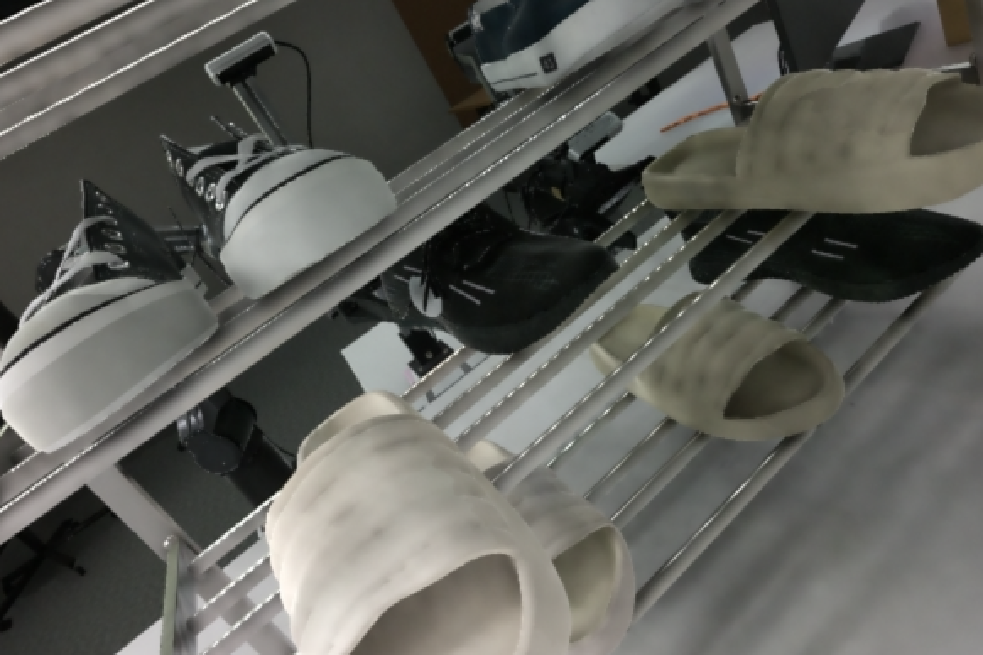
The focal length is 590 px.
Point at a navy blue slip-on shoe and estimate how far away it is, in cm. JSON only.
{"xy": [566, 0], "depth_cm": 34.4}
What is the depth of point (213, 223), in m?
0.303
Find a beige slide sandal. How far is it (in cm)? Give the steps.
Pixel: (784, 152)
Edges: (839, 69), (842, 212)
Apparent span = sqrt((842 - 839)^2 + (212 - 69)^2) = 143 px
Real span ≈ 9.4 cm
Depth = focal length * real span / apparent span = 590 * 9.4 / 143 = 38.8 cm
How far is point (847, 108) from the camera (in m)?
0.350
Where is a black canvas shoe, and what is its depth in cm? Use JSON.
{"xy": [247, 200], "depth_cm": 25.0}
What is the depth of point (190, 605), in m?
0.378
